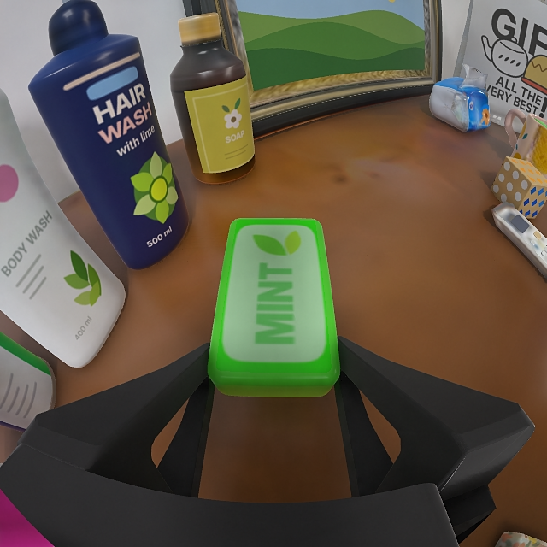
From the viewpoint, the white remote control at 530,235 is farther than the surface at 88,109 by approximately 9.3 centimeters.
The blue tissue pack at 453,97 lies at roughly 34.1 centimeters from the camera.
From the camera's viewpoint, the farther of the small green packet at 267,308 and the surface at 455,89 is the surface at 455,89.
